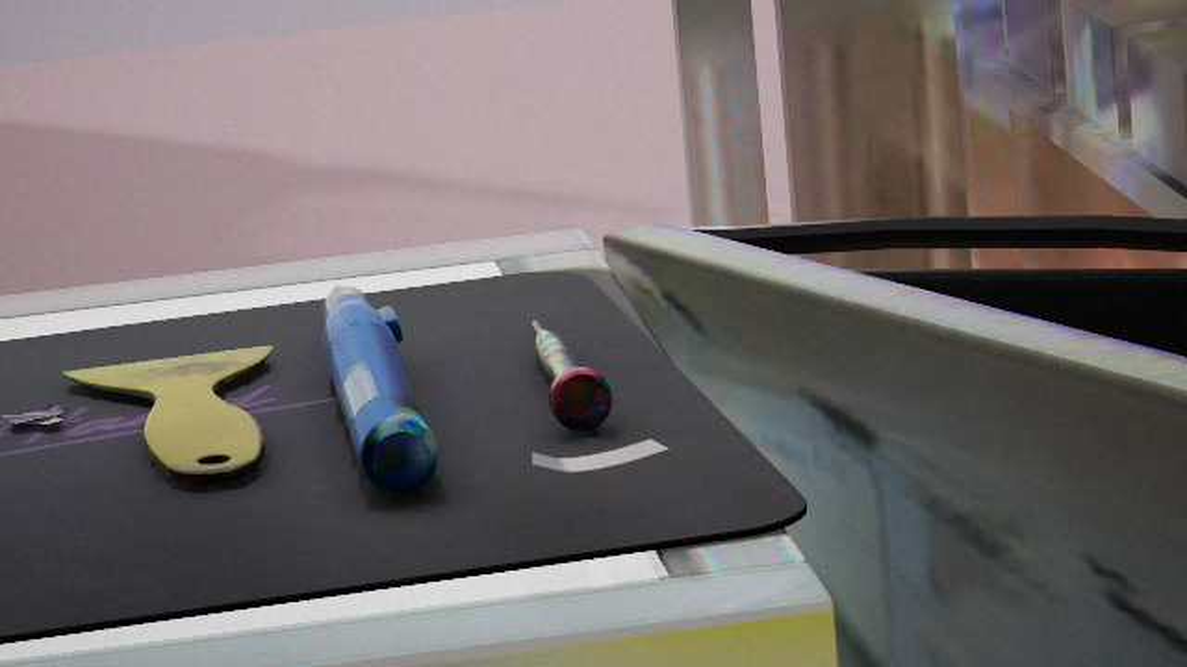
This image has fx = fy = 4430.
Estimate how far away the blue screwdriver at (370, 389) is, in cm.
121.4
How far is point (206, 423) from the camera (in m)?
1.15
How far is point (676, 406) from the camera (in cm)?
114.4
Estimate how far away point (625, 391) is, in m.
1.16
